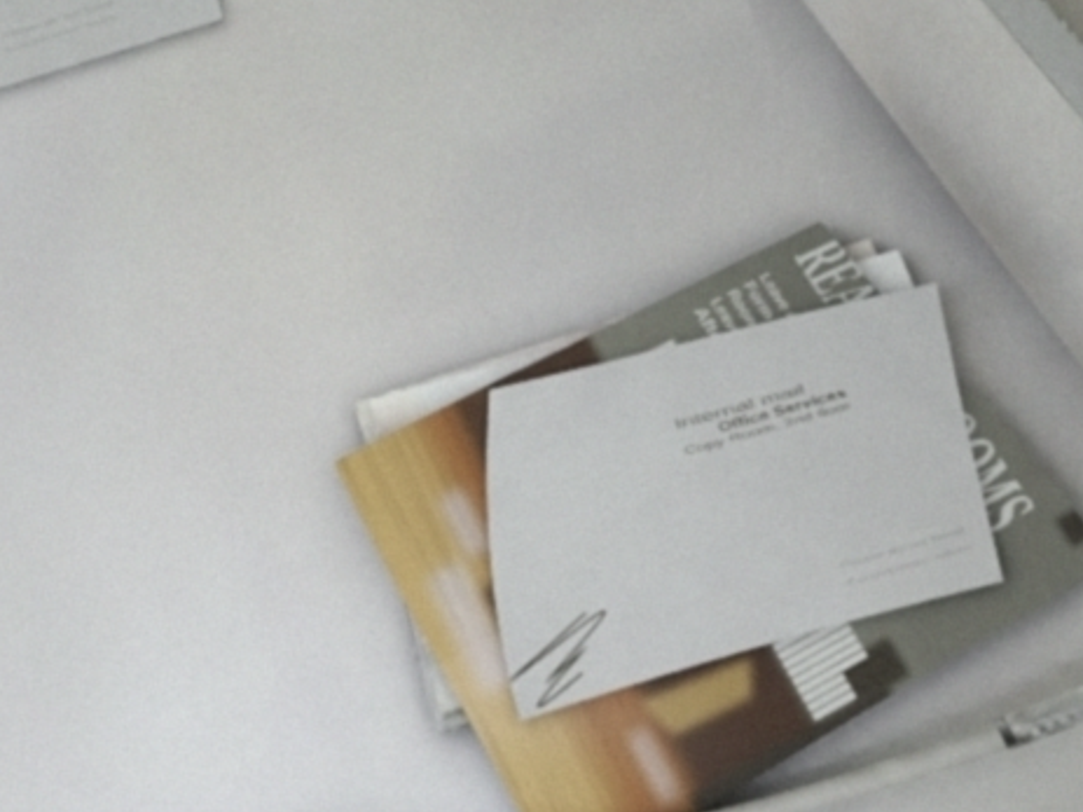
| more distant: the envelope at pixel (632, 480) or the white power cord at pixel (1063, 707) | the envelope |
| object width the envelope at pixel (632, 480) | 14 cm |
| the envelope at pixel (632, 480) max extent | 22 cm |
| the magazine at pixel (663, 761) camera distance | 39 cm |
